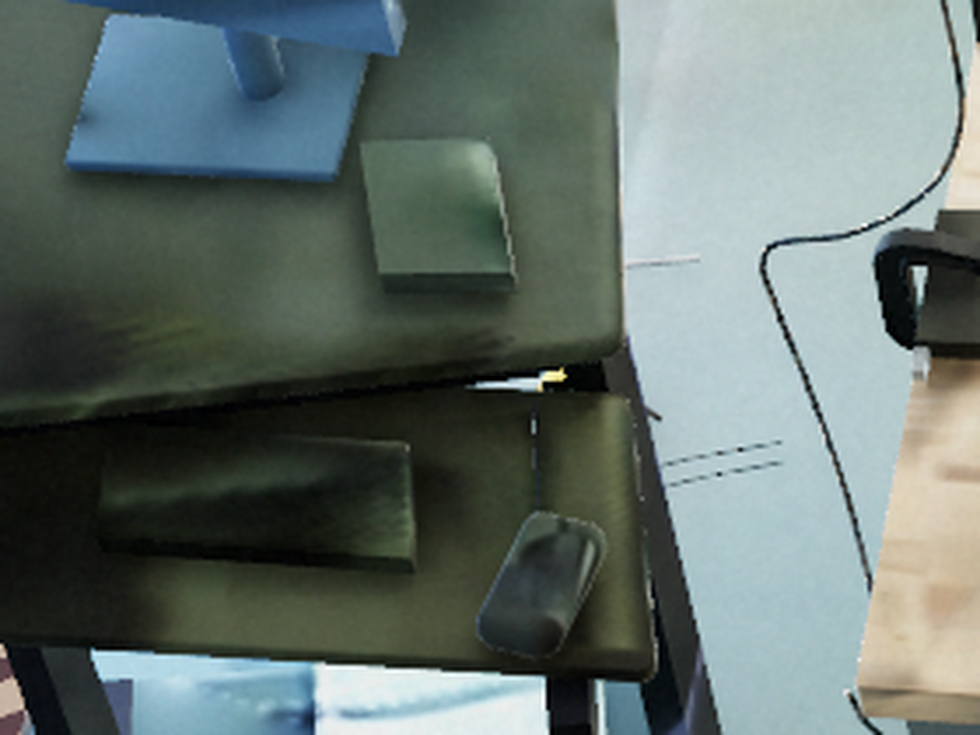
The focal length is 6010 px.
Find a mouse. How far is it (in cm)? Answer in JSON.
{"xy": [551, 547], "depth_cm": 411.6}
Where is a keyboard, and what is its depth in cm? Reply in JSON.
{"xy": [260, 512], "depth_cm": 418.4}
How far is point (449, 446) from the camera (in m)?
4.221
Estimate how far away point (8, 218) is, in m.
4.272
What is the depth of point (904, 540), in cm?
417.9
